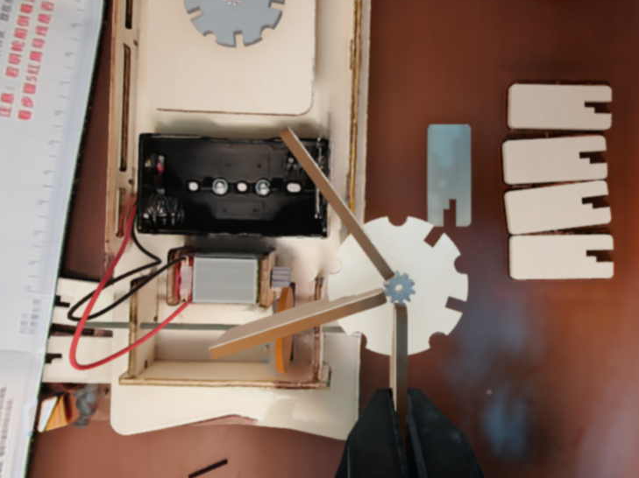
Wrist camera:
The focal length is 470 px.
The distance of the partly assembled paddle wheel at x=384, y=288 from pixel x=306, y=102 is about 6.8 cm.
From the viewpoint of this photo, the partly assembled paddle wheel at x=384, y=288 is 9.6 cm away.
From the viewpoint of this photo, pixel x=590, y=178 is 15.4 cm away.
Pixel x=337, y=266 lies at a distance from pixel x=590, y=178 of about 9.2 cm.
Along the camera's viewing axis, pixel x=337, y=266 is 16.0 cm out.
